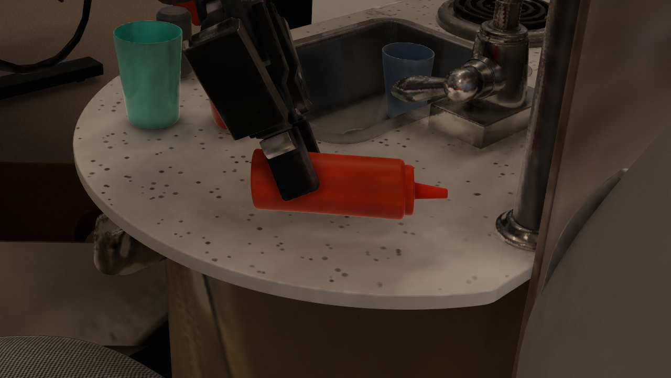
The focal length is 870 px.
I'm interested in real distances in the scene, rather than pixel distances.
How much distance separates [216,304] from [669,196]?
0.62 meters

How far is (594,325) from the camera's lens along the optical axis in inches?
8.25

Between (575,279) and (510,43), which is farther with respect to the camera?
(510,43)

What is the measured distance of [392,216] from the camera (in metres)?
0.49

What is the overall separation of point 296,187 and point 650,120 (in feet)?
0.72

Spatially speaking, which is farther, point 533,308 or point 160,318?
point 160,318

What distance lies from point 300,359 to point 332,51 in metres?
0.29

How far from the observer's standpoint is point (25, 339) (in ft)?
1.87

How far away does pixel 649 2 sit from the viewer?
0.46m

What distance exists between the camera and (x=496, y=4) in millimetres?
619

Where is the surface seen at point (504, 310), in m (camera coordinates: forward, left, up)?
(0.529, -0.103, -0.074)

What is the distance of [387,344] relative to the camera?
624mm

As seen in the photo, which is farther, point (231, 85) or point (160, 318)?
point (160, 318)

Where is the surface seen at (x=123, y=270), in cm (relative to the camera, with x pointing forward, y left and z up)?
(76.4, 18.6, -7.2)

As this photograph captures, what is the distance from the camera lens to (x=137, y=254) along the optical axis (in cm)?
76.8

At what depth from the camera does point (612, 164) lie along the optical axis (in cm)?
50.6

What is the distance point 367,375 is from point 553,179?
0.26m
